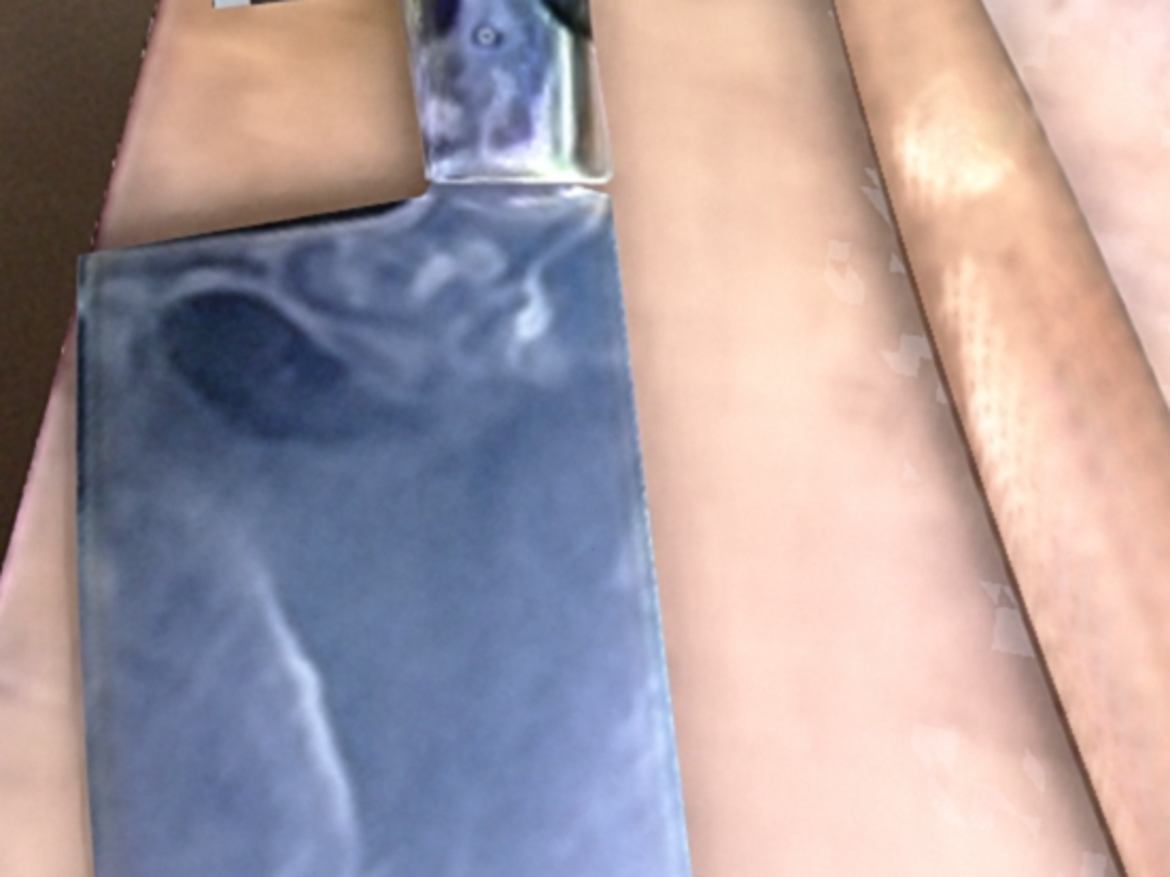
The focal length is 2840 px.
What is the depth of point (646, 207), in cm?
40.7
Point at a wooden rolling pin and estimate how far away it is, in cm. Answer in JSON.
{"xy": [1033, 436], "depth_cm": 36.7}
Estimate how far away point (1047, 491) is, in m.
0.364
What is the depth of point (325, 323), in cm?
39.2
